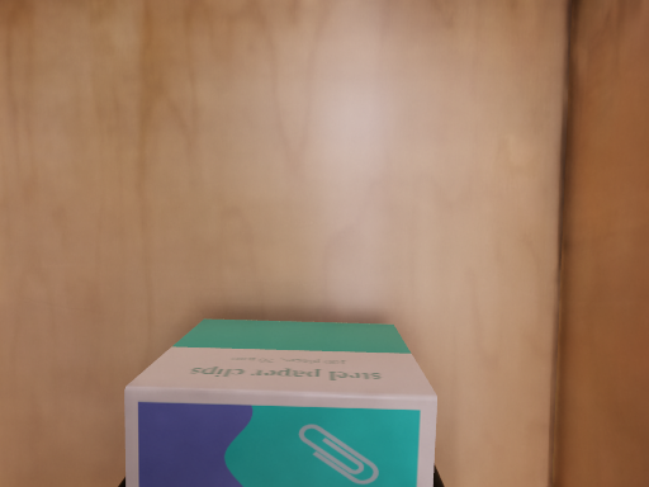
| camera-to-spot at pixel (180, 32) distance | 148 mm |
| the spot at pixel (80, 353)–the spot at pixel (211, 433) distance | 97 mm |
| true distance the spot at pixel (22, 221) to the spot at pixel (180, 32) | 97 mm |
| the spot at pixel (22, 221) observed depth | 150 mm |
| Euclidean distance the spot at pixel (553, 124) to the spot at pixel (430, 100) | 49 mm |
| the spot at pixel (211, 433) distance from lens | 86 mm |
| the spot at pixel (80, 353) observed depth | 152 mm |
| sensor-to-spot at pixel (58, 33) distance | 148 mm |
